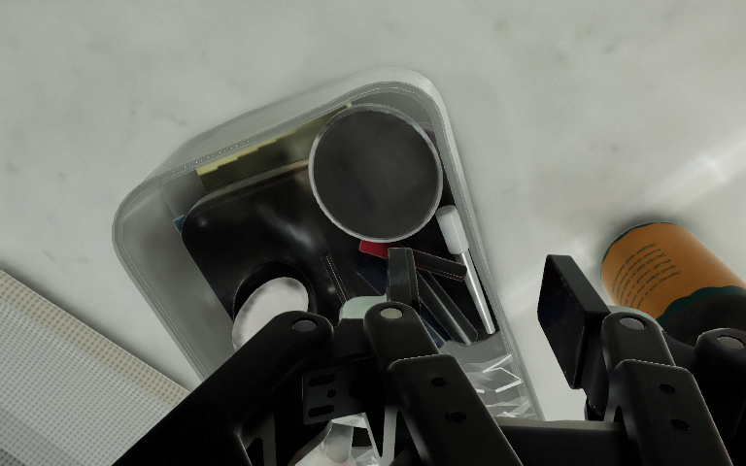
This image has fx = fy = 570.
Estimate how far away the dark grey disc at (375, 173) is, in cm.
23.5
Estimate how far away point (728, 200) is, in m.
0.266
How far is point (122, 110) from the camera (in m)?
0.258
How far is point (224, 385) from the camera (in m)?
0.099
